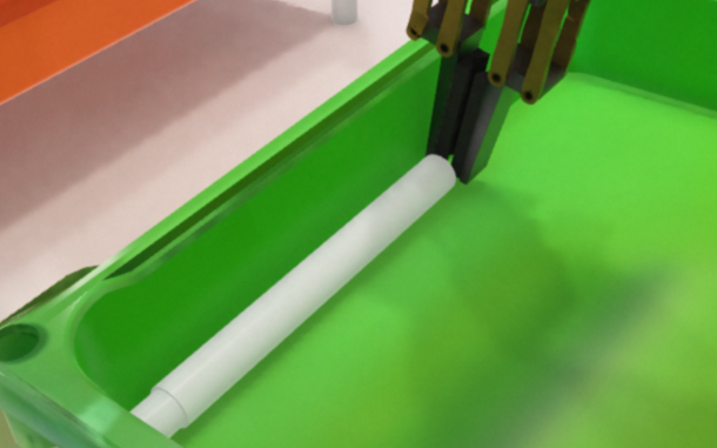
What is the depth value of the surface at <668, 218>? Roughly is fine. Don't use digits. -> fifty-five centimetres
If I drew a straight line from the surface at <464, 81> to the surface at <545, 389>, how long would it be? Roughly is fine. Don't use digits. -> sixteen centimetres
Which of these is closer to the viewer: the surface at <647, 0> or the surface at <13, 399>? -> the surface at <13, 399>
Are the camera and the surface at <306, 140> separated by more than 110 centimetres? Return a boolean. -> false
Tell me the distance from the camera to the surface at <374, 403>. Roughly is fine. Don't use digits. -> forty-six centimetres
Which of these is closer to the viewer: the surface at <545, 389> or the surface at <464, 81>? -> the surface at <545, 389>
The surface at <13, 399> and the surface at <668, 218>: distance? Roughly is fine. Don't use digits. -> thirty-four centimetres
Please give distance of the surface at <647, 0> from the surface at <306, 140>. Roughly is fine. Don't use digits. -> twenty-four centimetres
